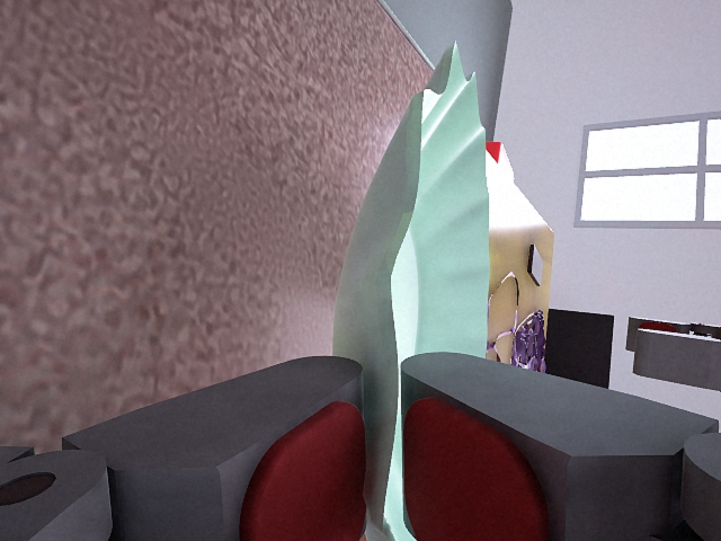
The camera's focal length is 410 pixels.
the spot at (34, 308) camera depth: 117 mm
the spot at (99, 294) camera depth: 132 mm
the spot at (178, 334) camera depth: 157 mm
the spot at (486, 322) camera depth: 244 mm
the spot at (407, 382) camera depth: 82 mm
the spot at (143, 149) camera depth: 141 mm
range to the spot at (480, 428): 63 mm
